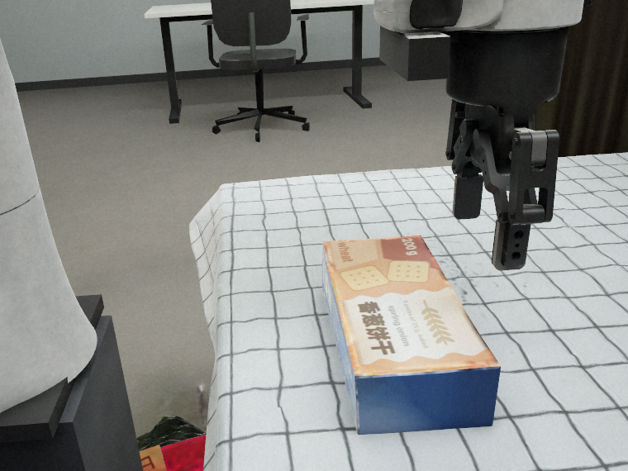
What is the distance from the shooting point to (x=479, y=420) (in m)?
0.40

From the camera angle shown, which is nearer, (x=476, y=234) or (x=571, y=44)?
(x=476, y=234)

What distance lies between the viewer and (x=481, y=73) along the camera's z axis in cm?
38.6

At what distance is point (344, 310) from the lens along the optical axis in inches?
17.39

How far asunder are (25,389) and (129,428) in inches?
7.33

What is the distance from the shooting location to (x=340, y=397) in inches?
16.76

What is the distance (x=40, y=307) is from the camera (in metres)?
0.41

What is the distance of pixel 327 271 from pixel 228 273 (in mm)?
142

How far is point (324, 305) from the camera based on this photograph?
540mm

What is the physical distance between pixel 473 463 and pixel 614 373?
0.498ft

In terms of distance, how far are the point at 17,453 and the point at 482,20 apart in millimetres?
437

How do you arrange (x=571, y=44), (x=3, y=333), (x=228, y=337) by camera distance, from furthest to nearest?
(x=571, y=44) > (x=228, y=337) > (x=3, y=333)

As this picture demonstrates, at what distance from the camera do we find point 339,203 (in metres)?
0.76

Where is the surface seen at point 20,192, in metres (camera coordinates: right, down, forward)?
(-0.201, -0.029, 0.388)

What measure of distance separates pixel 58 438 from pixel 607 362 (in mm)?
417

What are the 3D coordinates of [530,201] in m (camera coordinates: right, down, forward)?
(0.146, -0.023, 0.402)

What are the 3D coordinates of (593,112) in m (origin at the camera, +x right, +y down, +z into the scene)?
(0.465, -0.205, 1.003)

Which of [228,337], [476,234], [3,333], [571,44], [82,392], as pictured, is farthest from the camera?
[571,44]

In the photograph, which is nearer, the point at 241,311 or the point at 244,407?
the point at 244,407

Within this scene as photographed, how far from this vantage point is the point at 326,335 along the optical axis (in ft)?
1.62

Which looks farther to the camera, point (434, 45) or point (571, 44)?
point (571, 44)

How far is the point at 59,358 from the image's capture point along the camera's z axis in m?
0.43

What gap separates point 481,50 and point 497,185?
0.293 feet
